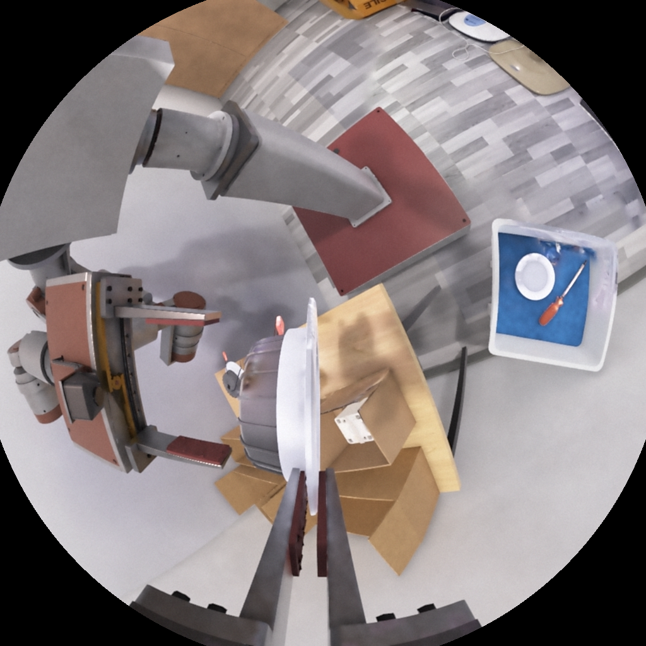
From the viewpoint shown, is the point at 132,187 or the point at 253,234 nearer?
the point at 132,187

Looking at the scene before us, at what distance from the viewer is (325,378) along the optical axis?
0.450 m

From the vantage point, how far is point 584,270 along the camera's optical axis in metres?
0.355

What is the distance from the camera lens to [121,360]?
0.423 feet

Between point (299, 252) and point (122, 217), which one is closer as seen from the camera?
point (122, 217)

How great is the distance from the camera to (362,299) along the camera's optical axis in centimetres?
36.5

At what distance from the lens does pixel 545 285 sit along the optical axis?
428 mm

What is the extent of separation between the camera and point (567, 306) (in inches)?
16.28

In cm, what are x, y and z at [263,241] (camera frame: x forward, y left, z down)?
(117.1, 31.4, -43.1)

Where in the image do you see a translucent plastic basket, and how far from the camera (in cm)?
[585,356], 35.1 cm

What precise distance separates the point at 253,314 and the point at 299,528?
0.952 metres

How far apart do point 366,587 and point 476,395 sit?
0.663 metres

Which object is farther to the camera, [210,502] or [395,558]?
[210,502]

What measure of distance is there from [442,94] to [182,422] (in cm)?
174.1

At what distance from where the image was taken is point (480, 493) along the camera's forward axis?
310 millimetres

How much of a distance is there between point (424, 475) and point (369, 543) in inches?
7.65

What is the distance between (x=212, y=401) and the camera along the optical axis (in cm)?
69.4

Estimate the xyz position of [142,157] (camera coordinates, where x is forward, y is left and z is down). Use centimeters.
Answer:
(20.5, 25.5, -23.4)
